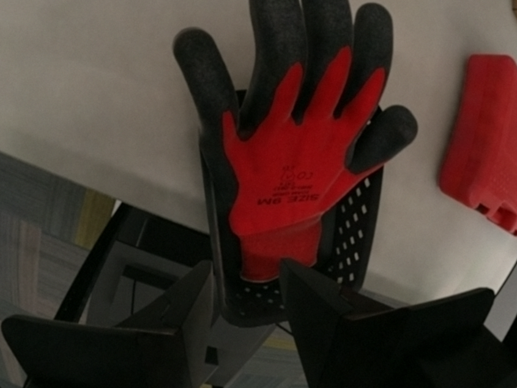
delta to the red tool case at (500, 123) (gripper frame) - right by 29.8 centimetres, then up by 10.4 centimetres, then forward by 9.0 centimetres
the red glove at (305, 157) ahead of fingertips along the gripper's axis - 6.0 centimetres
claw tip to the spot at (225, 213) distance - 13.5 centimetres
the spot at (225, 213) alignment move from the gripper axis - left by 0.6 centimetres, then down by 1.7 centimetres
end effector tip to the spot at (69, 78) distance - 21.0 centimetres
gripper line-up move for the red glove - right by 4.0 centimetres, then up by 4.2 centimetres
